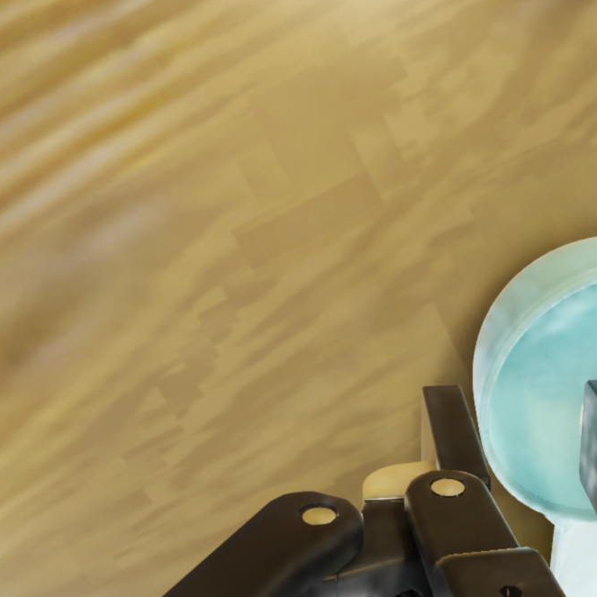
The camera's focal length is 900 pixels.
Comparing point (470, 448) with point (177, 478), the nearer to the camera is point (470, 448).
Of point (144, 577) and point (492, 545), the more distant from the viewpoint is point (144, 577).
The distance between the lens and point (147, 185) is 7.6 inches.
